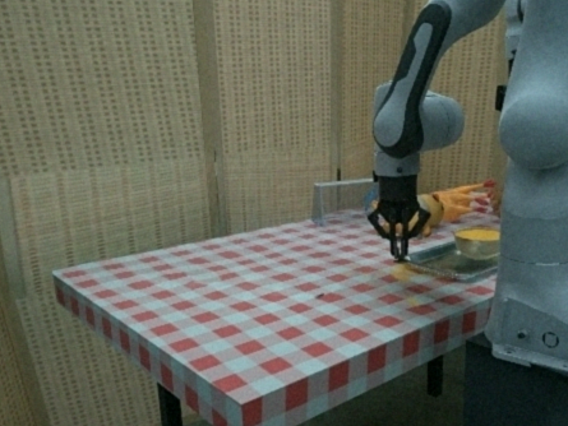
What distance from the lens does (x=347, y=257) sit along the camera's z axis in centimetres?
141.5

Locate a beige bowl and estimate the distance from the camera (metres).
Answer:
(485,246), 1.299 metres

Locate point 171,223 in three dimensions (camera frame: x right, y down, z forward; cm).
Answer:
(-33.9, 3.3, 180.1)

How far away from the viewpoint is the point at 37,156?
1.589 meters

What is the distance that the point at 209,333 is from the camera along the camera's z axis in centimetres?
101.0

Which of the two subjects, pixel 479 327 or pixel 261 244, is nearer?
pixel 479 327

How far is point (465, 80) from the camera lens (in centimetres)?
232.4

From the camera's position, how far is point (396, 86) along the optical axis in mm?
1004

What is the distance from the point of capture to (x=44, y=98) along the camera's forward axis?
157.3cm

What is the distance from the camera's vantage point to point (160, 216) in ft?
5.842

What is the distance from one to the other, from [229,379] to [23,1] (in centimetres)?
116.2

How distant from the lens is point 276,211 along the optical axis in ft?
6.603

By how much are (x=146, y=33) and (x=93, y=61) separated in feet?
0.547

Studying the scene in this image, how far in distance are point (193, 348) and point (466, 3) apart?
69.2 cm

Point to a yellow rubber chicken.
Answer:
(467, 203)

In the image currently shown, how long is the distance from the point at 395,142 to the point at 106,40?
3.181ft

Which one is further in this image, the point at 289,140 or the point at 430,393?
the point at 430,393

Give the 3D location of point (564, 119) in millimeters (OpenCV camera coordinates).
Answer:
(345, -115, 736)

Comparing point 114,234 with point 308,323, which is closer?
point 308,323
